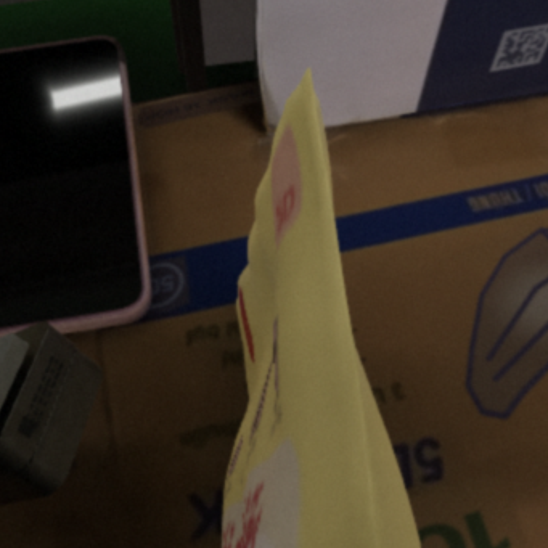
If you measured straight from the surface at (47, 241) to the phone at pixel (24, 127) with a ruler, what would you get? Use m. Approx. 0.066 m.
hey which is further back, the surface at (372, 450) or the phone at pixel (24, 127) The phone at pixel (24, 127).
Distance of the surface at (122, 118) relative to the surface at (142, 229)? Use m. Approx. 0.063 m.
How much is the distance from the surface at (372, 450) to the surface at (2, 347)? Use m. Approx. 0.102 m.
